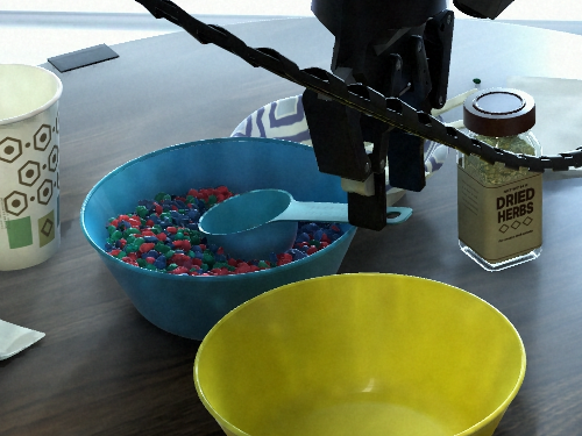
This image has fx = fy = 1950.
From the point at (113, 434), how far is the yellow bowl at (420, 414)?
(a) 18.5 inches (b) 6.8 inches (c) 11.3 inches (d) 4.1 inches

b

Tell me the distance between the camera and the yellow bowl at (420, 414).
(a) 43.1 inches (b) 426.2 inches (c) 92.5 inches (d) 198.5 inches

a

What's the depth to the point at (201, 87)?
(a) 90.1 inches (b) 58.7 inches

b

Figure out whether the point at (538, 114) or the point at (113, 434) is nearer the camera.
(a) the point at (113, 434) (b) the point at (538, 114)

a

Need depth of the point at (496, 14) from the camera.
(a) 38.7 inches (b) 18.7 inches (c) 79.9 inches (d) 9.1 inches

a

